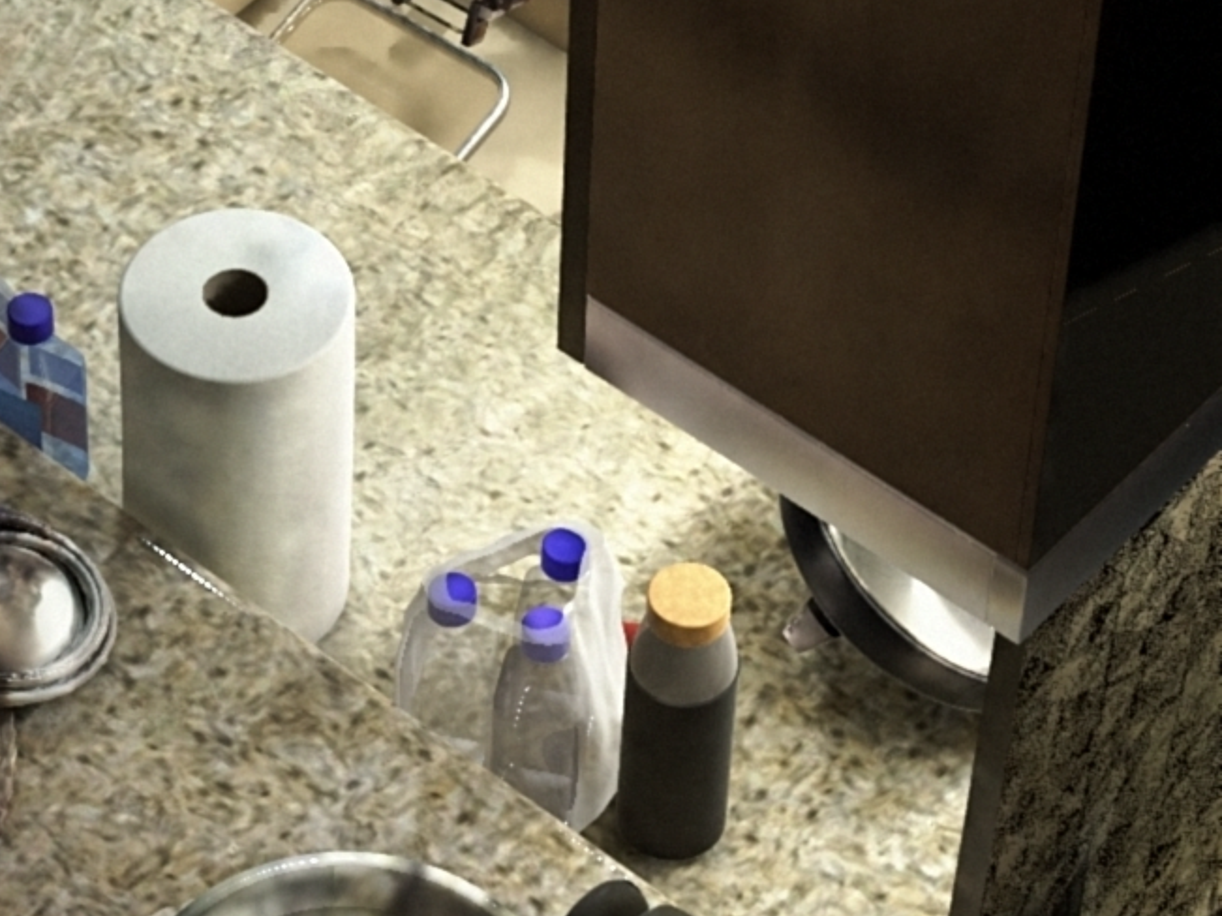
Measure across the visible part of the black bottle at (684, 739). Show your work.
Actual span ≈ 7.0 cm
Opposite edges: (621, 734), (733, 744)
Span in the image = √((733 − 621)² + (744 − 734)²) = 112 px
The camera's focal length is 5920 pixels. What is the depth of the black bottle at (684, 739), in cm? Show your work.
Depth = focal length × actual span / span in the image = 5920 × 7.0 / 112 = 370.0 cm
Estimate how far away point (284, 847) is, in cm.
363.1
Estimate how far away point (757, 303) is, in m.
3.12
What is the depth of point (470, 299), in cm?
409.2
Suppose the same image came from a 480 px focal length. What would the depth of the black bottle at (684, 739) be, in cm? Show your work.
Depth = focal length × actual span / span in the image = 480 × 7.0 / 112 = 30.0 cm
